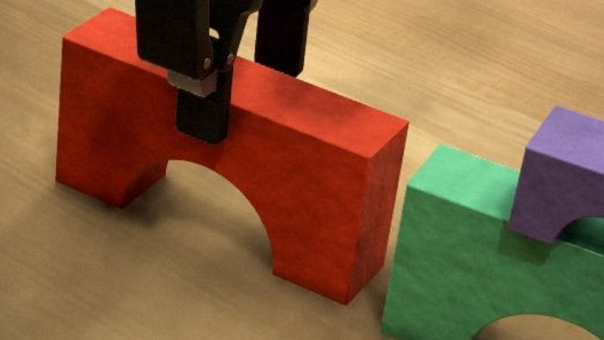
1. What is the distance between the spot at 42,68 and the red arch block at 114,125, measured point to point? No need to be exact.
Looks like 13 cm.
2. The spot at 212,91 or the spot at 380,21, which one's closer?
The closer one is the spot at 212,91.
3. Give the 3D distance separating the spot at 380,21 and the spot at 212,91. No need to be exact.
~27 cm
